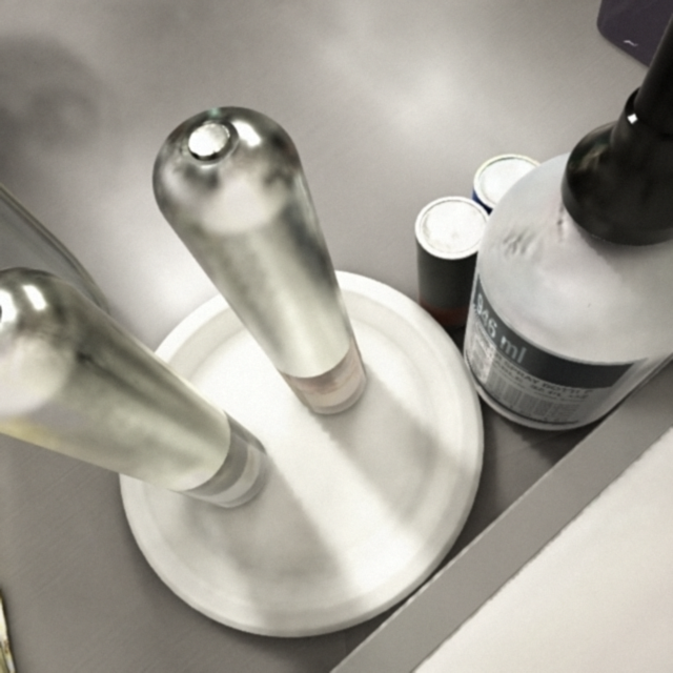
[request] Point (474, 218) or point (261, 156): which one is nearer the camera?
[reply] Point (261, 156)
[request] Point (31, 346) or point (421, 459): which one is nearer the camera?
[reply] Point (31, 346)
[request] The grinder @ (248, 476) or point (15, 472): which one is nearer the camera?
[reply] The grinder @ (248, 476)
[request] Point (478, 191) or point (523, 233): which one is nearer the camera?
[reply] Point (523, 233)
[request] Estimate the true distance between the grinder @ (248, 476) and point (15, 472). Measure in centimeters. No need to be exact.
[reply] 18 centimeters
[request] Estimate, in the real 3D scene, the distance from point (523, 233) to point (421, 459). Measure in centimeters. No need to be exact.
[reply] 16 centimeters
